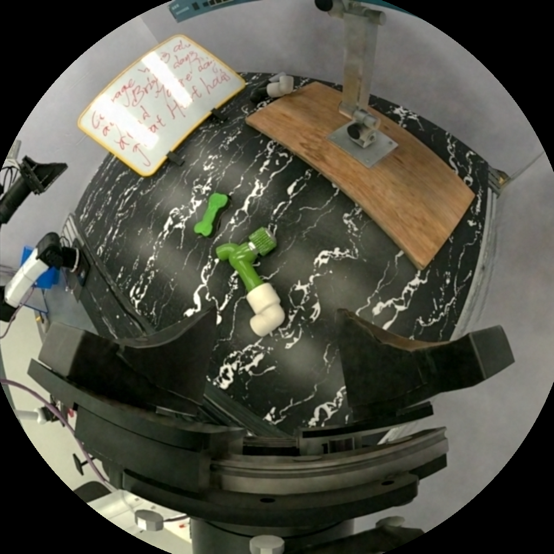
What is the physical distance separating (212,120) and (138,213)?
28.4cm

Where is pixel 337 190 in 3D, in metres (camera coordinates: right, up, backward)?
(0.096, 0.138, -0.296)

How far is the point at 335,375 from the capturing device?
259 mm

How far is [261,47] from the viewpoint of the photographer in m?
0.30

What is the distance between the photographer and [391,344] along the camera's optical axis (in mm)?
71

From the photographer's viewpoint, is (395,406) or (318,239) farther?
(318,239)

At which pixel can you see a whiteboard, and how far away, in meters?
(190, 84), 0.294 meters

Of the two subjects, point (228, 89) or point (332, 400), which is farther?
point (228, 89)

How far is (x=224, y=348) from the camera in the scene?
0.963 feet

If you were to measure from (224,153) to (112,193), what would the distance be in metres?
0.37

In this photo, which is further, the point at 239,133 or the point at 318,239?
the point at 239,133

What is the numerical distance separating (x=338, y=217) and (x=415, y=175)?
168 millimetres

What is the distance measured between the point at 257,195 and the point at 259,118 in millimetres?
194

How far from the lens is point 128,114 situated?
263 millimetres

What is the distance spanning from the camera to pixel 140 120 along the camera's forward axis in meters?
0.28

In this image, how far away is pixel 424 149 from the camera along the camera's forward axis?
0.26 m

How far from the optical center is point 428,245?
244 millimetres

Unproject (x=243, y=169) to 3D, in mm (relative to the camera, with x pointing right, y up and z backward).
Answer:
(-61, 197, -333)
